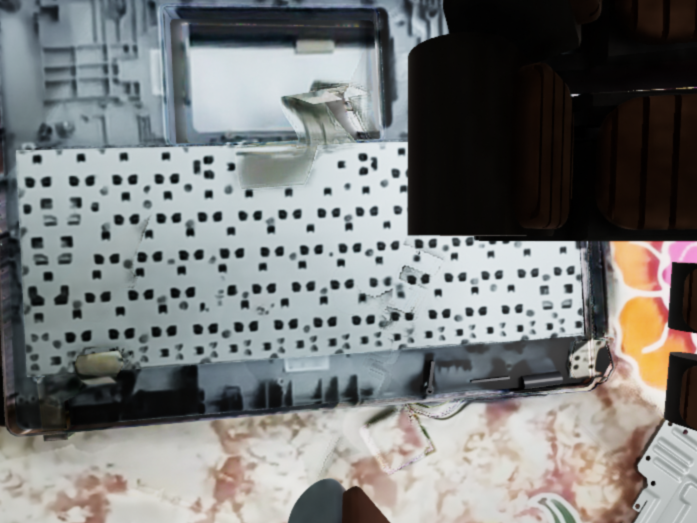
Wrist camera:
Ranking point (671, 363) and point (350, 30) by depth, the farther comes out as point (350, 30).
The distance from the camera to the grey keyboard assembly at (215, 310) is 22.5 centimeters.
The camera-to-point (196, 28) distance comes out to 24.3 centimeters.
